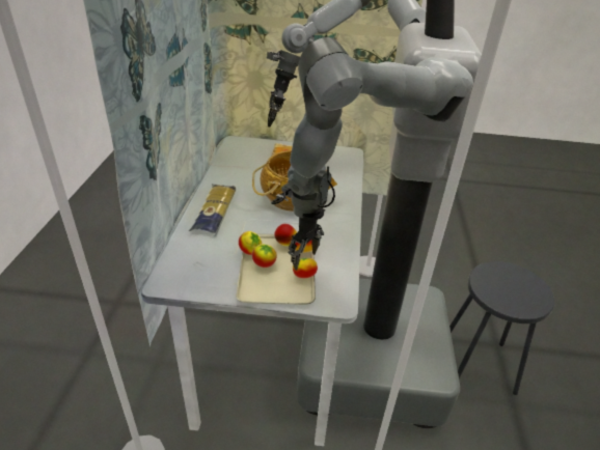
**Question:** How far off is the red yellow tomato at (265, 257) from whoever took this picture, in metres?
**Answer:** 1.39 m.

**Question:** How far apart are the stool at (506, 289) and the pasta packet at (205, 217) in real space, point to point, in metres?
**Answer:** 1.16 m.

**Question:** Which one is more in the foreground, the point at (329, 39) or the point at (385, 345)?
**Answer:** The point at (329, 39).

**Question:** Between the red yellow tomato at (265, 257) and the point at (271, 287), what's the distance, in metres?
**Answer:** 0.09 m.

